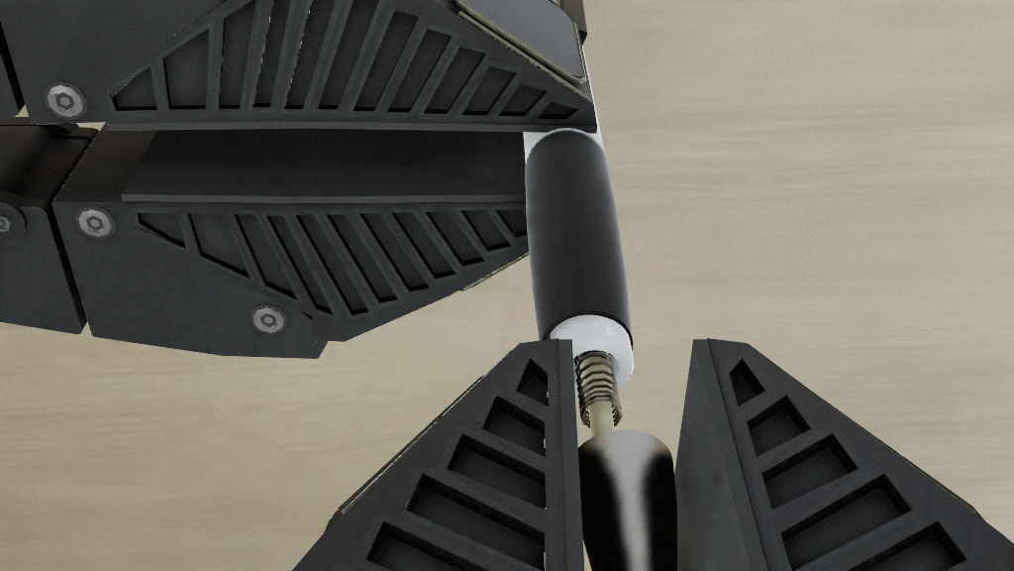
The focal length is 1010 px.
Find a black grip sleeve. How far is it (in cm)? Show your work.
Pixel: (558, 185)
Edges: (528, 247), (620, 238)
Size in pixels = √((620 - 528)² + (247 - 238)²) = 92 px
Real size ≈ 1.1 cm
Distance = focal length · real size / size in pixels = 1010 · 1.1 / 92 = 12.1 cm
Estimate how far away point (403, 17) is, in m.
0.125
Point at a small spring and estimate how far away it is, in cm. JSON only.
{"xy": [583, 399], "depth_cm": 9.7}
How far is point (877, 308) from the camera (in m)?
0.312
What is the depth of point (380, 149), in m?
0.150
